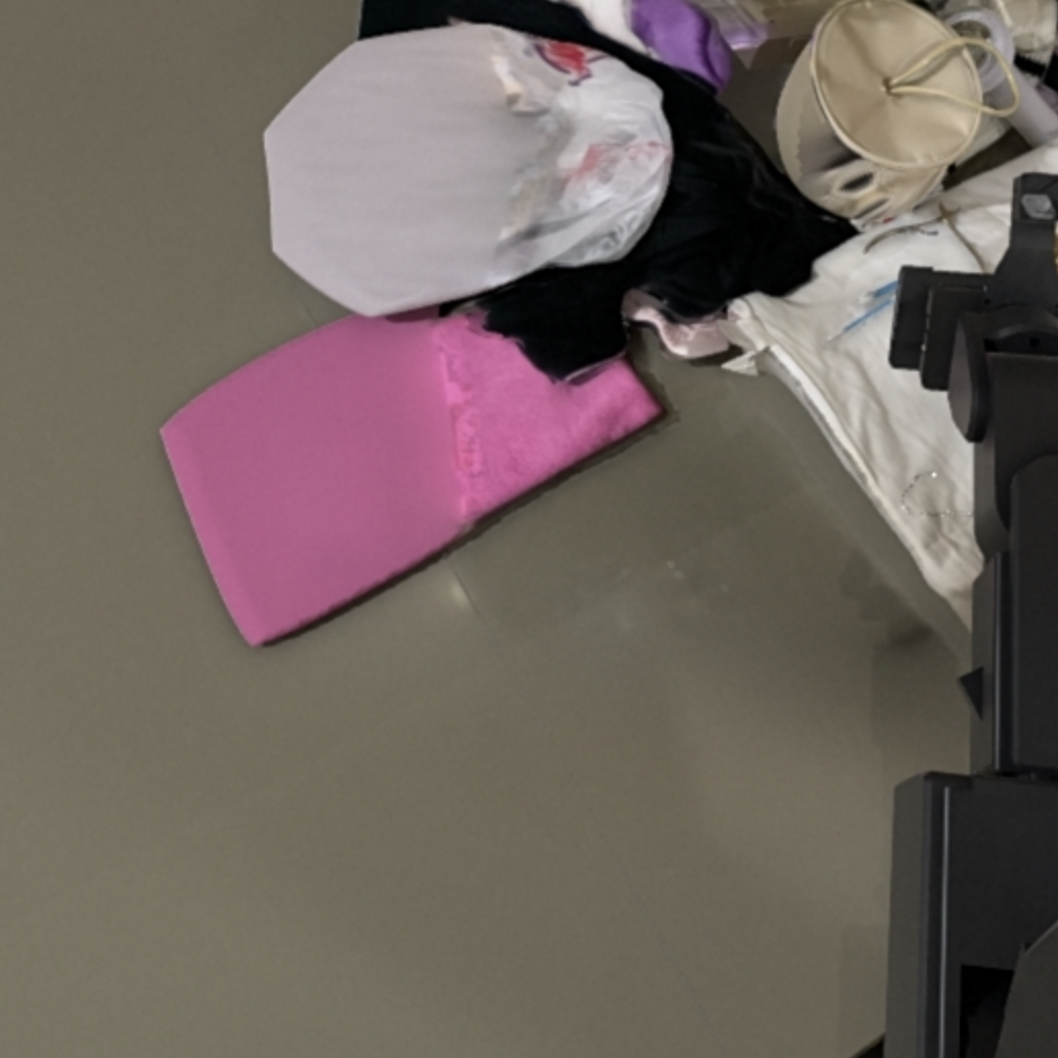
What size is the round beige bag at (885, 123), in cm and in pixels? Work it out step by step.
Real size: about 16.9 cm
Endpoints: (838, 215), (940, 18)
Size in pixels = sqrt((940 - 838)^2 + (215 - 18)^2) = 222 px
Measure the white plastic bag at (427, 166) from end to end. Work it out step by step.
Real size: about 32.2 cm
Endpoints: (270, 198), (666, 119)
Size in pixels = sqrt((666 - 270)^2 + (198 - 119)^2) = 404 px
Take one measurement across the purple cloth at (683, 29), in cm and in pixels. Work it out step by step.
Real size: about 5.5 cm
Endpoints: (658, 59), (703, 7)
Size in pixels = sqrt((703 - 658)^2 + (59 - 7)^2) = 69 px
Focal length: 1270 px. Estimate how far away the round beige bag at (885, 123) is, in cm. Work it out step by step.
Depth = focal length * real size / size in pixels = 1270 * 16.9 / 222 = 96.7 cm
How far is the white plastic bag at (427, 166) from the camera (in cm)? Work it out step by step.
Depth = focal length * real size / size in pixels = 1270 * 32.2 / 404 = 101.2 cm
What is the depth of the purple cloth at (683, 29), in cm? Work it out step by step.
Depth = focal length * real size / size in pixels = 1270 * 5.5 / 69 = 101.2 cm
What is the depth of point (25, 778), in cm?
77.6
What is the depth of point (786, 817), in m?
0.757
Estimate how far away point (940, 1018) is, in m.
0.518
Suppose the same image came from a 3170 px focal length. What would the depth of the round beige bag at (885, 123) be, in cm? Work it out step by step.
Depth = focal length * real size / size in pixels = 3170 * 16.9 / 222 = 241.3 cm
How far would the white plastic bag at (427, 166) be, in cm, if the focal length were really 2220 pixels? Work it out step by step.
Depth = focal length * real size / size in pixels = 2220 * 32.2 / 404 = 176.9 cm
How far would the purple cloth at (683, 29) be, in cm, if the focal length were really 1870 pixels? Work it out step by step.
Depth = focal length * real size / size in pixels = 1870 * 5.5 / 69 = 149.1 cm
